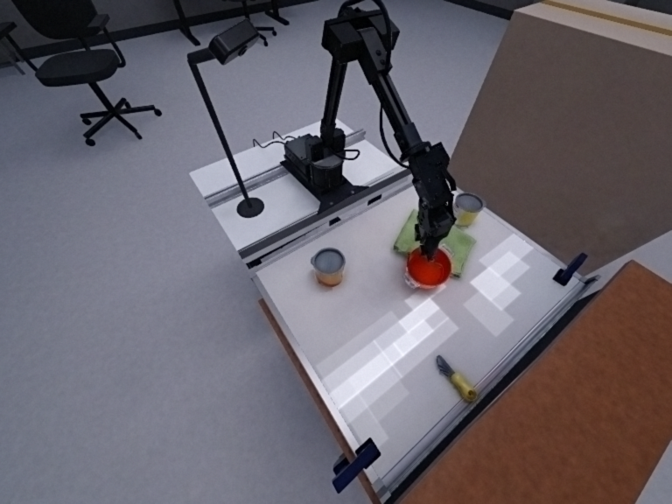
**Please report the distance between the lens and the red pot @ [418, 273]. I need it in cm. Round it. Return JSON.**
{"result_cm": 57}

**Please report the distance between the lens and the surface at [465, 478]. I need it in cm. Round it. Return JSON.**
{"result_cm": 31}

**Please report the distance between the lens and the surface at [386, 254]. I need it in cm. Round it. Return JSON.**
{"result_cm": 61}

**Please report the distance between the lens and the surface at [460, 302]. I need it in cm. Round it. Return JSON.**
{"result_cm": 54}

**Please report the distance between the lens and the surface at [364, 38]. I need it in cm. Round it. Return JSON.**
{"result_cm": 35}

